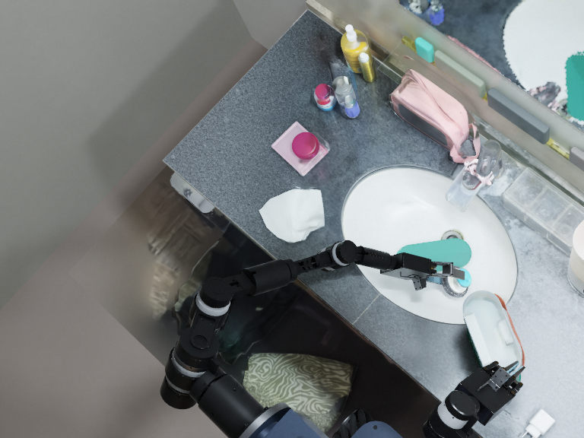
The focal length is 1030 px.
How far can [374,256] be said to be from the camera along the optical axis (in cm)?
256.0

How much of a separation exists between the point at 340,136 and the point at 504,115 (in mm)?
512

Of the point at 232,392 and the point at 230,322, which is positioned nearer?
the point at 232,392

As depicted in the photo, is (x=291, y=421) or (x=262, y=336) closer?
(x=291, y=421)

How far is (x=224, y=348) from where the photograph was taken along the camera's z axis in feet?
11.188

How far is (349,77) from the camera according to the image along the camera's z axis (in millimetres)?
2837

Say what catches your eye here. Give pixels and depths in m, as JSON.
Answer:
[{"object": "crumpled white sheet", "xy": [287, 216], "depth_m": 2.744}, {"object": "pink soap dish", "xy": [285, 150], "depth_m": 2.806}]

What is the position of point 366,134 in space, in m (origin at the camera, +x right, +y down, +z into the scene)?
(0.199, -0.226, 2.774)

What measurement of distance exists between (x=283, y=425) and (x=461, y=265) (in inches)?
38.86

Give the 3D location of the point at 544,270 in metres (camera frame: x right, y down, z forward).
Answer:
(0.629, 0.128, 2.563)

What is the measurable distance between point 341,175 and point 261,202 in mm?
225

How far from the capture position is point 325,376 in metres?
3.365

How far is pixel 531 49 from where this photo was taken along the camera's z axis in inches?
81.19

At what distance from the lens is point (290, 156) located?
2.797m

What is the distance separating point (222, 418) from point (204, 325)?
198 millimetres

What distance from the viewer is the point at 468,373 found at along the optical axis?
2524 millimetres

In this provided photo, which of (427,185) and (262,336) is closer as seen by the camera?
(427,185)

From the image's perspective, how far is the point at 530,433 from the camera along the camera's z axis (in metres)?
2.435
